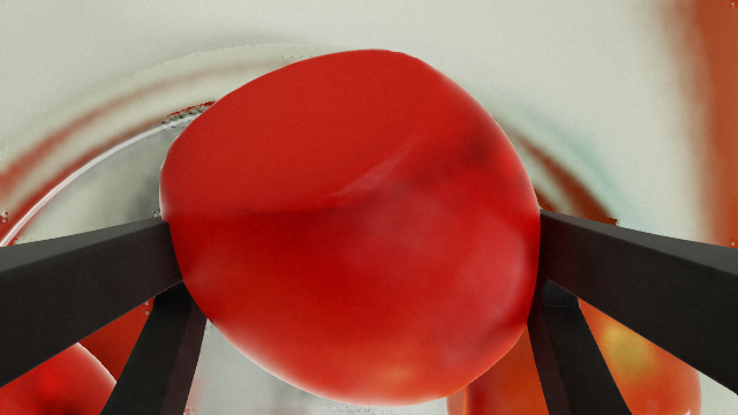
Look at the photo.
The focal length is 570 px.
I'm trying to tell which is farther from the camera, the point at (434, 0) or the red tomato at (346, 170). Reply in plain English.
The point at (434, 0), it's more distant.

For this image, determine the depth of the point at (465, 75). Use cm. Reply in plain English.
Somewhere near 15.0cm.

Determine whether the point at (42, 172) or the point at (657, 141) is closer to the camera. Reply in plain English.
The point at (657, 141) is closest.

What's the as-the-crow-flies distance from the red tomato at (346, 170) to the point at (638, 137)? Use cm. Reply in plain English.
roughly 8.1cm

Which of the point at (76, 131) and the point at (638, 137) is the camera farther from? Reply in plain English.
The point at (76, 131) is farther.

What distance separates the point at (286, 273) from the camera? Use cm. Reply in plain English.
Around 7.8cm.

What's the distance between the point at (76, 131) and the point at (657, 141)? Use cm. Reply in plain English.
Estimated: 14.5cm.

